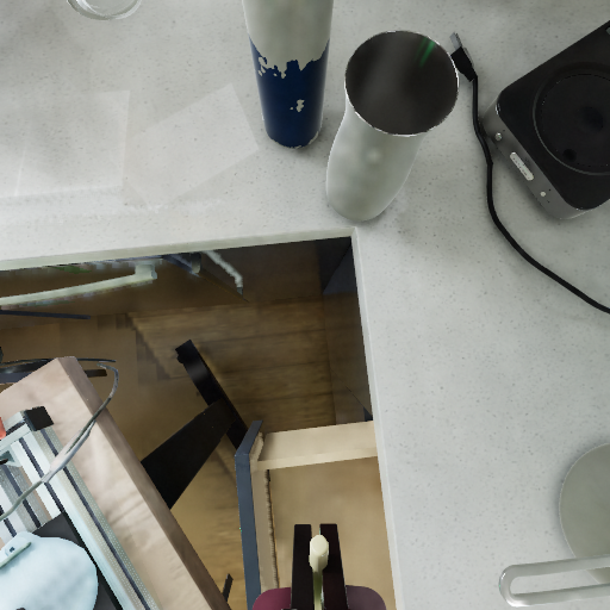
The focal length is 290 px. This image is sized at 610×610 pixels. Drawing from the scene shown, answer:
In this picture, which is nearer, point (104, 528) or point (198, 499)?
point (104, 528)

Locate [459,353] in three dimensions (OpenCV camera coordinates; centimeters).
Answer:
(18.4, 5.7, 34.3)

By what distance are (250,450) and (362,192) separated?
34.5 centimetres

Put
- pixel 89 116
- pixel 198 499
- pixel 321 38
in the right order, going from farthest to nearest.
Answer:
pixel 198 499
pixel 89 116
pixel 321 38

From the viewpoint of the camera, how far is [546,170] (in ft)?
1.07

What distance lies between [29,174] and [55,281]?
0.21 m

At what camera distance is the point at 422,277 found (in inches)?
13.84

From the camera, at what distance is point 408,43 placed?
213 millimetres

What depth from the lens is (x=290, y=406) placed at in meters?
1.22

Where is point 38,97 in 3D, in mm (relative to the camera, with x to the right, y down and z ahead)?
(-339, -265, 367)

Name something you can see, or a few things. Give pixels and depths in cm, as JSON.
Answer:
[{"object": "black power cord", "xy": [461, 53], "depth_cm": 35.2}, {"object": "silver flared cup", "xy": [379, 76], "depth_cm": 23.7}, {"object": "silver pot", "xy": [583, 515], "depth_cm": 29.1}]

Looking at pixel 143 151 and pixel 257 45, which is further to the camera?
pixel 143 151

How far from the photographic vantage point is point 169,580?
0.47 m

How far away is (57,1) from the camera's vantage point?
14.95 inches

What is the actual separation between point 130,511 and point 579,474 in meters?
0.63

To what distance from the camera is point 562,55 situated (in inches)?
13.37

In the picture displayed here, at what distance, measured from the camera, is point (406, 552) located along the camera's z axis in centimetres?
32.2

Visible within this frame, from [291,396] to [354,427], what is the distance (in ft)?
2.54
